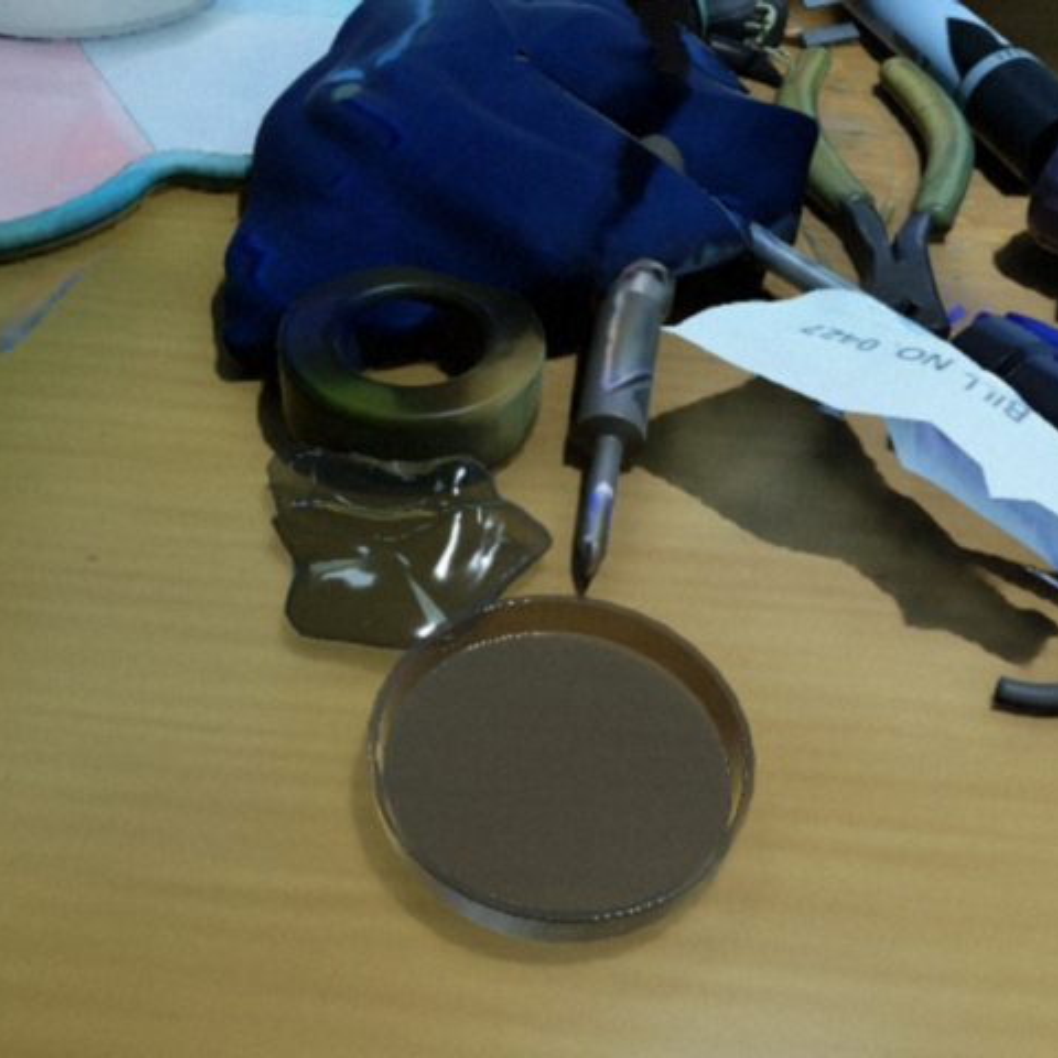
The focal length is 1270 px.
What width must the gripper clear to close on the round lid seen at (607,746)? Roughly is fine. 5 centimeters.
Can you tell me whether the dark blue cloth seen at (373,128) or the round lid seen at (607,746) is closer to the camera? The round lid.
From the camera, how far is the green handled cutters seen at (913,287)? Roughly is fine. 25 centimeters.
